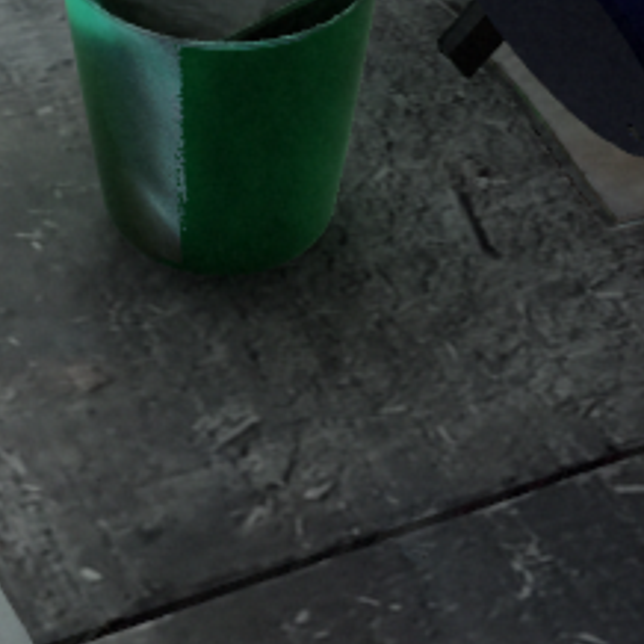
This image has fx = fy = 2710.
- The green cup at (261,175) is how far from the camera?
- 684 millimetres or so.
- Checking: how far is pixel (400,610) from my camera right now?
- Close to 637 millimetres.
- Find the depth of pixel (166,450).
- The camera is 669 millimetres from pixel (166,450).
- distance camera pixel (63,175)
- That's 741 millimetres.
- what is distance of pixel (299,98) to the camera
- Somewhere near 669 millimetres.
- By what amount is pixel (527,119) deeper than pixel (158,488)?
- Approximately 113 millimetres.
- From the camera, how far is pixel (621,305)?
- 718 millimetres.
